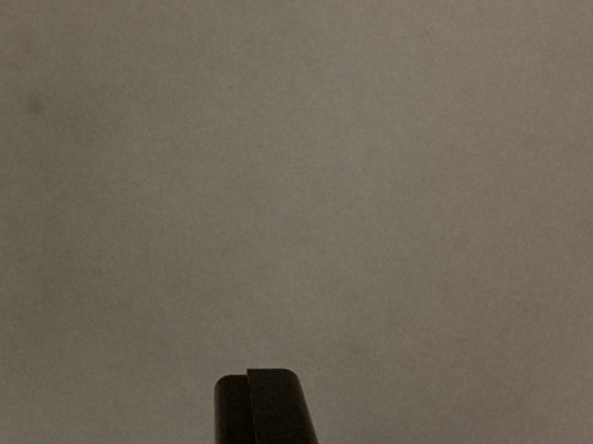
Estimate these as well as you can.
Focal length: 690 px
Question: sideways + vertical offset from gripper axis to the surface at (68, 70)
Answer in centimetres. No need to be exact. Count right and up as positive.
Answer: [-5, 5]

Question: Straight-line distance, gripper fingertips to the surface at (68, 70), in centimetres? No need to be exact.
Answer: 14

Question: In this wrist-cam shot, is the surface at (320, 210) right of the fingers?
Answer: Yes

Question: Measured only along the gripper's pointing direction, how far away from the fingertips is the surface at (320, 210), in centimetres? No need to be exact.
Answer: 14

